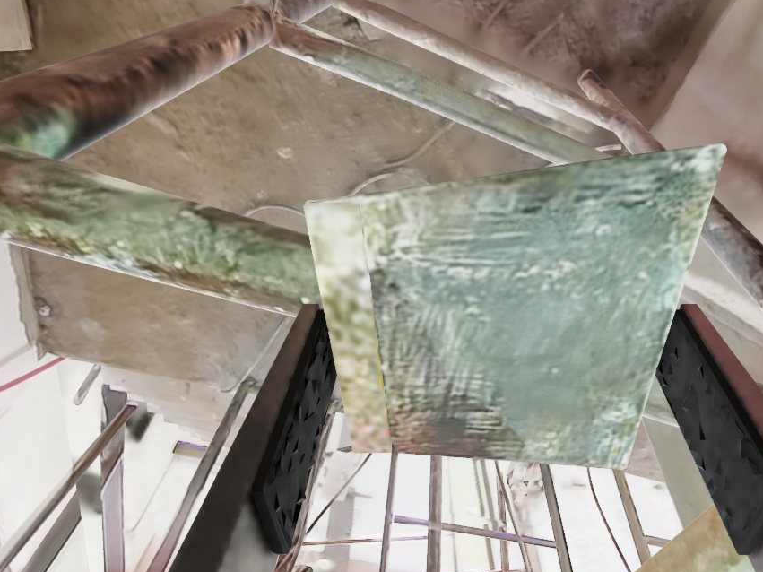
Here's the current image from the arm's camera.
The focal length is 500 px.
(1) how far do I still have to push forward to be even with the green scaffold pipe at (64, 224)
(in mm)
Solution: 85 mm
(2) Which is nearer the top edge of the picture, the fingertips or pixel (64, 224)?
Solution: pixel (64, 224)
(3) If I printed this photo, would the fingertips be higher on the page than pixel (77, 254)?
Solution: no
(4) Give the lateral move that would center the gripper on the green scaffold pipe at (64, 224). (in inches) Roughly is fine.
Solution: 7 in to the left
